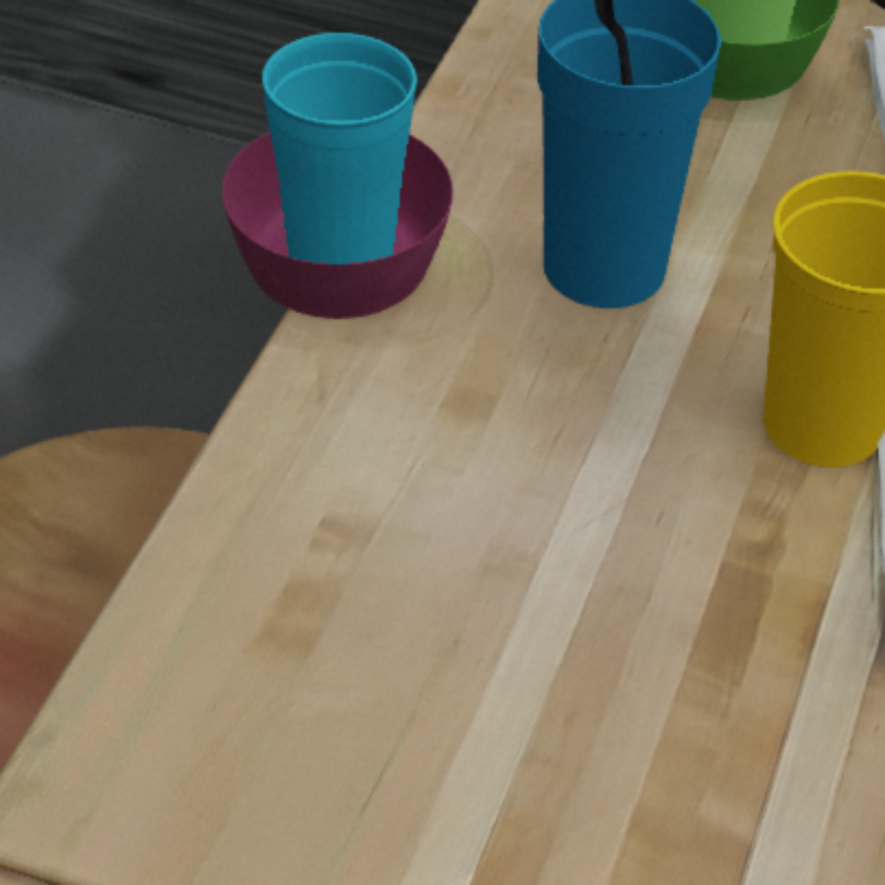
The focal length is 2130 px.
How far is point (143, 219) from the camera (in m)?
2.732
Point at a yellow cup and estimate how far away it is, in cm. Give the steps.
Location: (833, 237)
Edge pixels: (854, 462), (870, 172)
Apparent size = √((870 − 854)² + (462 − 172)²) = 290 px
Physical size ≈ 14.1 cm
Depth = focal length × physical size ÷ apparent size = 2130 × 14.1 ÷ 290 = 103.6 cm
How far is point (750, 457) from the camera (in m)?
1.050
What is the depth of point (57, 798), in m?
0.888
